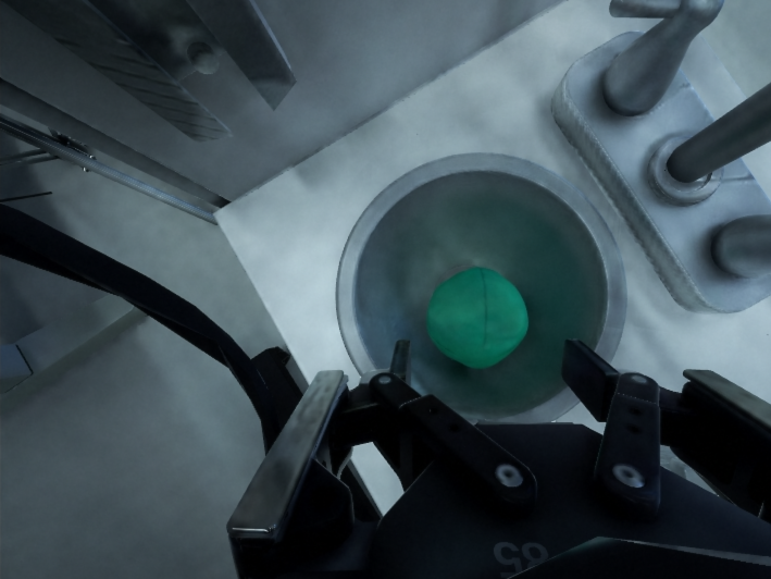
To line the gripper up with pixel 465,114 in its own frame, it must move 127 mm up.
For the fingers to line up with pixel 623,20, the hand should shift 84 mm to the right.
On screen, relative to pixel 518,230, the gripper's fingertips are lower.
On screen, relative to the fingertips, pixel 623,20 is higher.
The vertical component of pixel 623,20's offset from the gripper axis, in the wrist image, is 180 mm up.
